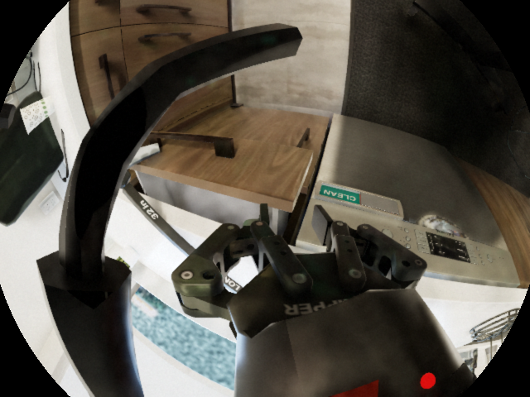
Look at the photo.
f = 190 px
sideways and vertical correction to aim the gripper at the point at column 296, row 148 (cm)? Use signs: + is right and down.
(4.3, -4.1)

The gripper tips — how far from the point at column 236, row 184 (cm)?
11.1

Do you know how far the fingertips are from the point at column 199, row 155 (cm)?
22.5

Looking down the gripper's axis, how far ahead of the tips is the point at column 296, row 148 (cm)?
19.1

